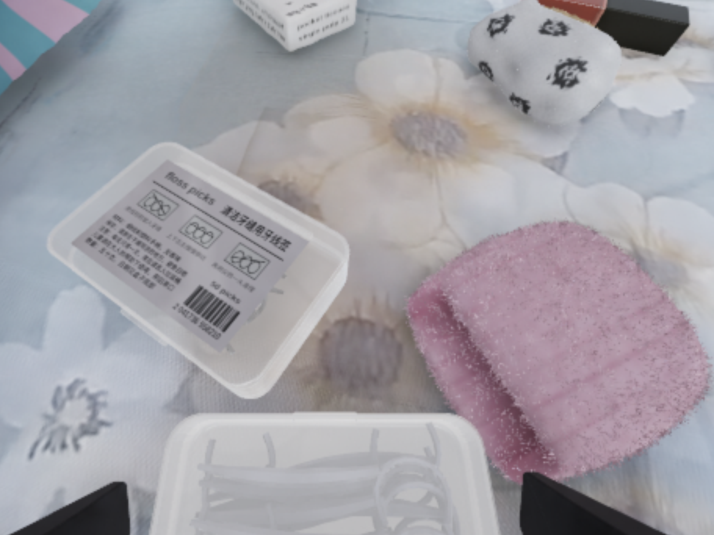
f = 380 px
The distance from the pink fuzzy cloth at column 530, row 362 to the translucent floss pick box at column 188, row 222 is 11.0 centimetres.
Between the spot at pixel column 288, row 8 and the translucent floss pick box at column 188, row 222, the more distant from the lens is the spot at pixel column 288, row 8.
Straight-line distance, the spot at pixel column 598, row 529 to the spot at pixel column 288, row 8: 22.3 centimetres.
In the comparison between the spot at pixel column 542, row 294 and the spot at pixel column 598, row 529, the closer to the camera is the spot at pixel column 598, row 529.
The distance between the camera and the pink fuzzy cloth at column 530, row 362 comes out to 10.6 centimetres.
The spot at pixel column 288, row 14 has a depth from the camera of 18.3 centimetres.
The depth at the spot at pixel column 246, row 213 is 12.6 centimetres.
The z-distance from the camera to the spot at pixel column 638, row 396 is 10.5 centimetres.
